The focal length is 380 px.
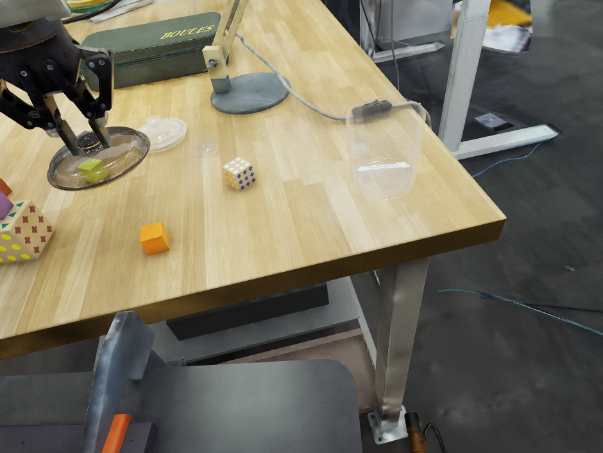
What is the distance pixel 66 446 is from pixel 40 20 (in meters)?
0.35

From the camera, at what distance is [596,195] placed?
1.42 metres

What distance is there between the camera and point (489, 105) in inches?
75.66

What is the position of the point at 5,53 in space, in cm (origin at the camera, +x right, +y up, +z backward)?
(-28.2, 16.4, -36.0)

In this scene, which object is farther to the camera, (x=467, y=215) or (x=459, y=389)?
(x=459, y=389)

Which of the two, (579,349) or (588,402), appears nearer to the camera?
(588,402)

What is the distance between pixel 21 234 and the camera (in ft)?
1.46

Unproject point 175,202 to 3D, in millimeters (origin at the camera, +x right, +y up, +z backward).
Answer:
(-171, 33, -513)

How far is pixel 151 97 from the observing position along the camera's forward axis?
2.448 ft

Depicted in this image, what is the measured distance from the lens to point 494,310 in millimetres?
1147

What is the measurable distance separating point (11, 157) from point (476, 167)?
1.57m

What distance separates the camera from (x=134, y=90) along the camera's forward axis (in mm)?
778

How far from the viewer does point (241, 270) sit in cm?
41.7

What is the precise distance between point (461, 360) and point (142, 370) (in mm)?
981

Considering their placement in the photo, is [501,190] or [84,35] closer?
[84,35]

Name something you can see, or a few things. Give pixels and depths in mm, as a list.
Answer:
- desk lamp (237,101): 672 mm
- orange block (154,239): 434 mm
- small puzzle cube (234,169): 498 mm
- beige patterned cube (9,238): 437 mm
- transparent pot lid (131,145): 452 mm
- clear round plastic lid (173,129): 616 mm

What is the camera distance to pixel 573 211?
1375mm

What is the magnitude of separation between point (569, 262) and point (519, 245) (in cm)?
15.2
